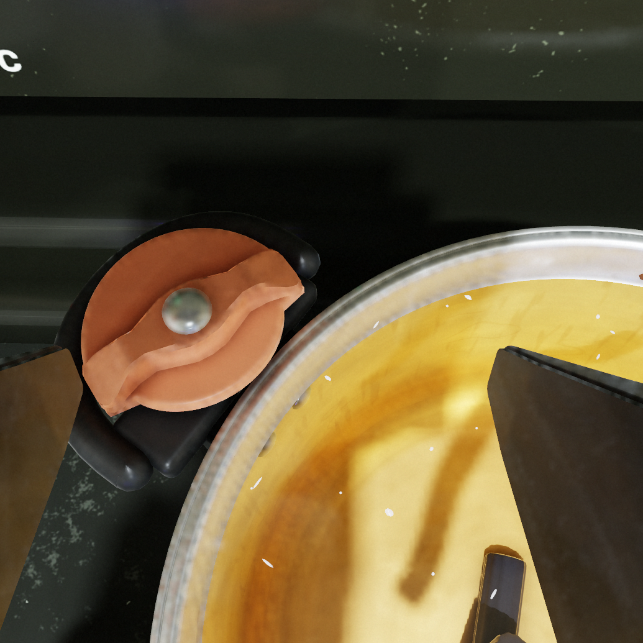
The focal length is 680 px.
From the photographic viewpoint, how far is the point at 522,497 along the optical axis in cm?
10.6

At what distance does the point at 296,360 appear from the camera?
18.3 cm

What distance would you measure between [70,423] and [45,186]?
0.824 ft

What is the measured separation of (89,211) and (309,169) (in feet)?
0.390

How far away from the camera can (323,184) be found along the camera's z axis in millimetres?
325

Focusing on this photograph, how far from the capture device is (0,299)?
0.343 metres

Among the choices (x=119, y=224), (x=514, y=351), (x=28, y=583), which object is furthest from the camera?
(x=119, y=224)

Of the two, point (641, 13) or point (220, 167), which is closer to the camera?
point (641, 13)

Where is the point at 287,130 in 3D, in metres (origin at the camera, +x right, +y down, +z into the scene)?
(-0.015, -0.083, 0.290)

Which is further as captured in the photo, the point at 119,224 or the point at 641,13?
the point at 119,224

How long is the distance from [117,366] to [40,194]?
0.210 m

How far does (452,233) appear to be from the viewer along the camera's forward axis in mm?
343

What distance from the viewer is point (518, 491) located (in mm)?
107

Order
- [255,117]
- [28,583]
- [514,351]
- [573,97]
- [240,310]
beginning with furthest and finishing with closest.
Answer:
[28,583]
[255,117]
[573,97]
[240,310]
[514,351]

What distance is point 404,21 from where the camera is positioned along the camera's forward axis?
19.7 centimetres

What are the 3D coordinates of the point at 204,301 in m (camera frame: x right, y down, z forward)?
(-0.029, -0.005, 0.169)

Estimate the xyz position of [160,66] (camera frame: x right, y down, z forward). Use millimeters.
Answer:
(-51, -81, 212)

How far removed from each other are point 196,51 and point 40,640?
0.838 feet

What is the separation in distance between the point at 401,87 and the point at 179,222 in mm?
83

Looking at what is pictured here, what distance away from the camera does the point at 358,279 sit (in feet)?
1.138

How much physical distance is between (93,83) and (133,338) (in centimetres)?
10.1

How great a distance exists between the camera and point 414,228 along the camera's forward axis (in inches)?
13.48
